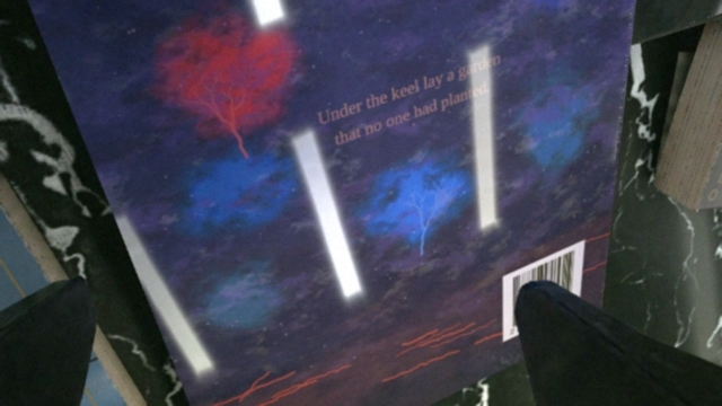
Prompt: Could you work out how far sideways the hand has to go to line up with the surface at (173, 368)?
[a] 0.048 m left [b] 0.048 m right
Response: [a]

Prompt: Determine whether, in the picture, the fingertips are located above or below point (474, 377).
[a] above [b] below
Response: [a]

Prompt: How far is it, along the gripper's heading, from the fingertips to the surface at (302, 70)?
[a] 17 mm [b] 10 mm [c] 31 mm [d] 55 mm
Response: [d]

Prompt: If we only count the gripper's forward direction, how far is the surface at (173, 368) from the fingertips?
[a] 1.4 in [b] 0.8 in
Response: [a]

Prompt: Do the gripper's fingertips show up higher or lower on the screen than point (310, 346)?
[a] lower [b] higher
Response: [b]

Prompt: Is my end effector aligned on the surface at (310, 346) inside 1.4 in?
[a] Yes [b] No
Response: [b]

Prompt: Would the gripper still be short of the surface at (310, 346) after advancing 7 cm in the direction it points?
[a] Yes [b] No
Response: [b]

